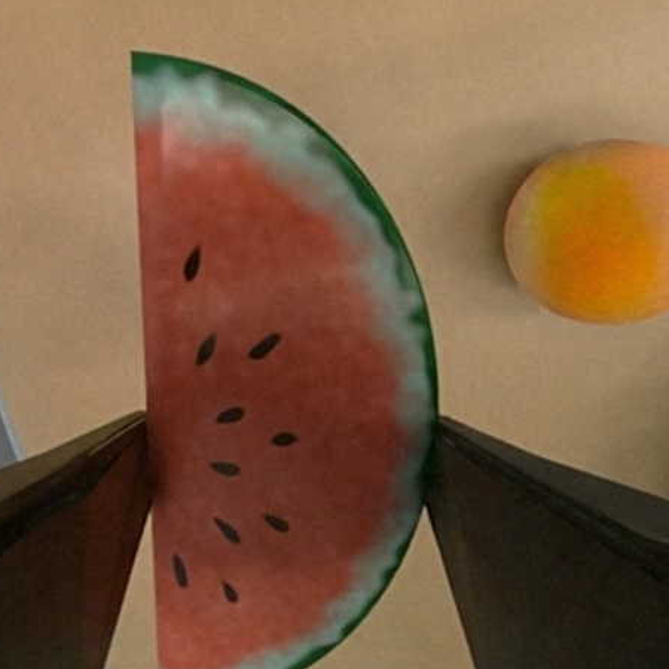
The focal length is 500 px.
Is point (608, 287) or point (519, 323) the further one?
point (519, 323)

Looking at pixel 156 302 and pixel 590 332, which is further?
pixel 590 332

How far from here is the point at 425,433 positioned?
10.7cm

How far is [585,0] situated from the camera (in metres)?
0.219

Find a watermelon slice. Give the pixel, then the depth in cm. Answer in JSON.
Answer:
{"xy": [275, 409], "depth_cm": 10.2}

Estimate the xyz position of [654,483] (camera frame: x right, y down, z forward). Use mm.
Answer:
(174, 79, 303)

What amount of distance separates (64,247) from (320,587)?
202mm

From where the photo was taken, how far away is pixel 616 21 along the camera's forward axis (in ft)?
0.733

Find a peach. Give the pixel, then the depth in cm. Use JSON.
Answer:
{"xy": [582, 237], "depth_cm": 18.6}

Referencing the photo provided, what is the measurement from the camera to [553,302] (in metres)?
0.210

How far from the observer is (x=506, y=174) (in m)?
0.241

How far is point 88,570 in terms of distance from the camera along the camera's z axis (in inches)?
3.03

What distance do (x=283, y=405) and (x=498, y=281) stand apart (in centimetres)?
18.7

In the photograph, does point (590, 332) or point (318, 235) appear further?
point (590, 332)

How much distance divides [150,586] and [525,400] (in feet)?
0.788

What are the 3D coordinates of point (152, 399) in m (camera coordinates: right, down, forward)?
(-0.038, 0.013, 0.100)

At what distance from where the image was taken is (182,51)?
0.691ft

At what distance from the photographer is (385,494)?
4.43 inches

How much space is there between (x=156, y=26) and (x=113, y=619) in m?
0.228
